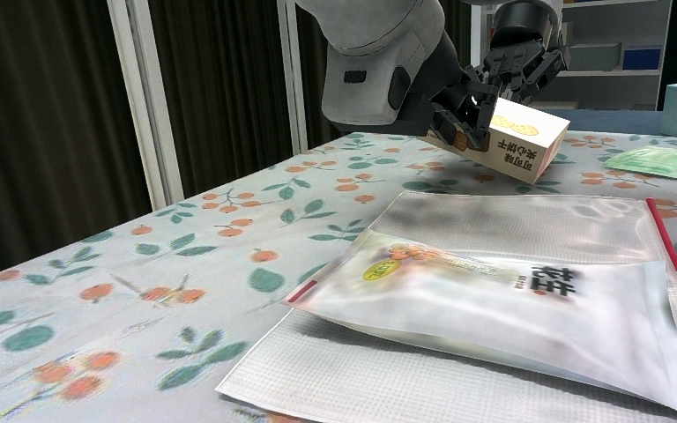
depth at the white snack bag at 584,304: 26.4 cm.
depth at the green flat packet at 651,155: 59.2 cm.
depth at the point at 642,132: 73.9 cm.
depth at the point at 129,376: 29.1 cm.
depth at the point at 326,173: 66.5 cm.
depth at the point at 232,247: 45.6 cm.
the point at 360,108/the point at 300,399 closer to camera: The point at 300,399.
est. distance the green flat packet at 651,155 to the white snack bag at 584,304: 42.3 cm.
